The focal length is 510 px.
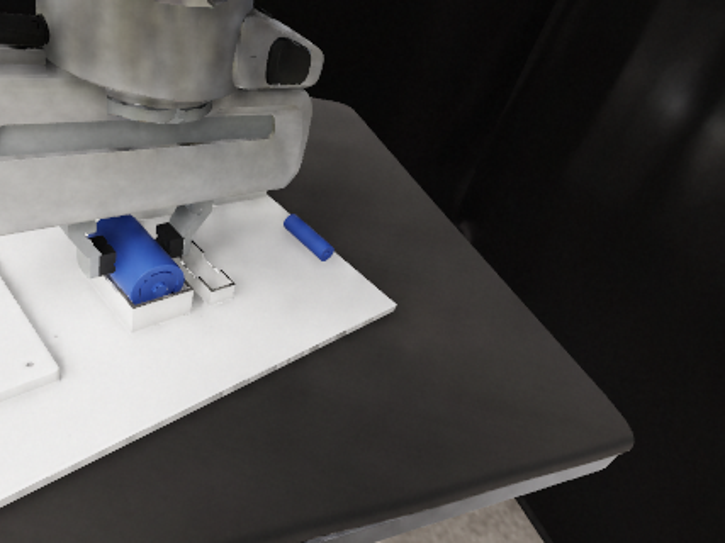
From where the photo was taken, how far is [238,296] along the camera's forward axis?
1.151 feet

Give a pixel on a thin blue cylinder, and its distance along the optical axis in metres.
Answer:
(308, 233), 0.415 metres

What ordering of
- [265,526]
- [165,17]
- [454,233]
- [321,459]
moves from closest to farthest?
[165,17] → [265,526] → [321,459] → [454,233]

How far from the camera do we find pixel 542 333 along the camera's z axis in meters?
0.44

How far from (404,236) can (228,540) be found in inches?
12.94

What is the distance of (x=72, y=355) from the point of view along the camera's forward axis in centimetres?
27.4

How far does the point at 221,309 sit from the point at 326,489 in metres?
0.14

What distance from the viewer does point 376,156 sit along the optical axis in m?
0.64

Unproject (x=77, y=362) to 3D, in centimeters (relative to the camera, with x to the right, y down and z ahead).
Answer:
(-15.3, 4.9, 27.2)

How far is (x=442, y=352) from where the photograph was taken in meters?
0.38

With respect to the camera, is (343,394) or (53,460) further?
(343,394)

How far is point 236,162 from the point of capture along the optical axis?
296mm

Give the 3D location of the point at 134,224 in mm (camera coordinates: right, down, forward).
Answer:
(-141, -29, 314)

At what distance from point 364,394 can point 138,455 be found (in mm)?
134

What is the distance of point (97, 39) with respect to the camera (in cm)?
19.7

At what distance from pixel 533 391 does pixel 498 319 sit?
7.7cm

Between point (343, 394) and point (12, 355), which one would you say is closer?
point (12, 355)

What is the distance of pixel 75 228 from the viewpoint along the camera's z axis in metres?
0.26
